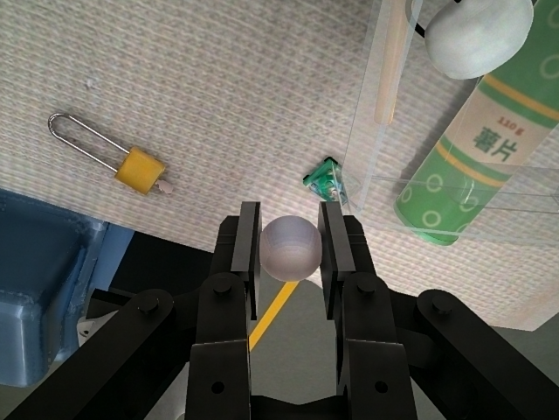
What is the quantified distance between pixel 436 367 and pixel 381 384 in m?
0.036

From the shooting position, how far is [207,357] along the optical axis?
0.080 metres

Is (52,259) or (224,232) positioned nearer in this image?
(224,232)

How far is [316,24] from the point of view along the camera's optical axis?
0.301 meters

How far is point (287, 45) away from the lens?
12.21 inches

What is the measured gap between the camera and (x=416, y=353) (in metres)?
0.102

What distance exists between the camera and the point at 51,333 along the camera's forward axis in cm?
54.5

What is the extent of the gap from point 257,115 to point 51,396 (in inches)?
11.61

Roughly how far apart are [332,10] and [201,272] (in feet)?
1.296

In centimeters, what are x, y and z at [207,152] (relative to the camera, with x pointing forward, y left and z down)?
(36.9, 6.9, -5.5)

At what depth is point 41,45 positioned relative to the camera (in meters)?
0.310

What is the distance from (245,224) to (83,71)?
0.911 ft

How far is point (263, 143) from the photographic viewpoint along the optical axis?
0.362m

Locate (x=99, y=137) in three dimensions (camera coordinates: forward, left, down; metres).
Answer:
(0.358, 0.169, -0.067)

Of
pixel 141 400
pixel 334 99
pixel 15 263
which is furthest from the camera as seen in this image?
pixel 15 263

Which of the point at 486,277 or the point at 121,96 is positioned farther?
the point at 486,277

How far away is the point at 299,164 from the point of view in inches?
14.76
